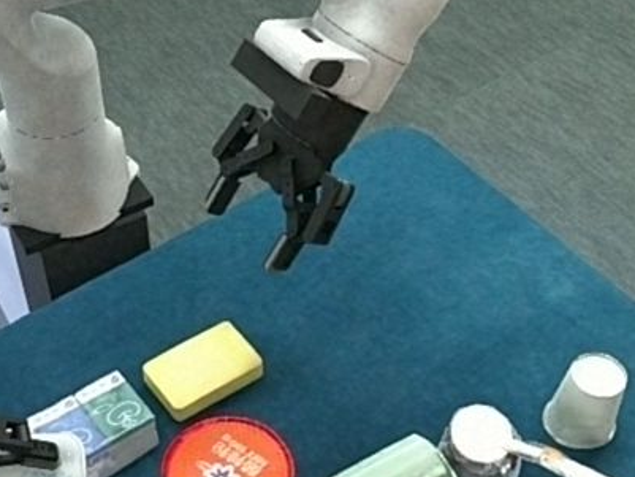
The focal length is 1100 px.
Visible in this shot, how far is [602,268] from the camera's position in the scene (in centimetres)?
234.6

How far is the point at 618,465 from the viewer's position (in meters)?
1.12

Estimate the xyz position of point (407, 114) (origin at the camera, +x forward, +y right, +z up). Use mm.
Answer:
(2670, 212, 291)

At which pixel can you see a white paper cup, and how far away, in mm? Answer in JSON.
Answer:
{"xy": [588, 376], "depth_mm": 1094}

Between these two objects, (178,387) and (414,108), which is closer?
(178,387)

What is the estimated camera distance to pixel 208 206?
1.01 meters

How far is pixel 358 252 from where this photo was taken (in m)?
1.31

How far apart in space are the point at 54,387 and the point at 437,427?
16.15 inches

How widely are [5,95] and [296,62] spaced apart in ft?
1.49

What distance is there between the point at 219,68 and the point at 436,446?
179.9 cm

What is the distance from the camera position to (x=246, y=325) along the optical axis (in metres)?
1.23

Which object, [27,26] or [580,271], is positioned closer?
[27,26]

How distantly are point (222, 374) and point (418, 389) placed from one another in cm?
21.2

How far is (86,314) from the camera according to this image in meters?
1.23

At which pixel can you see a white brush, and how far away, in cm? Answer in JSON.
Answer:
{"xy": [483, 431], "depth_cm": 109.6}

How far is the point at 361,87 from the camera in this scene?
0.91 m

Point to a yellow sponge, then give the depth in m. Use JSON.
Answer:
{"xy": [184, 384], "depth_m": 1.131}

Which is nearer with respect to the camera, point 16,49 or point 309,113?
point 309,113

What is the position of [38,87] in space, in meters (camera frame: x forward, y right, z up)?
(1.160, -0.295, 0.158)

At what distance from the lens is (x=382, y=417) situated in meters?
1.15
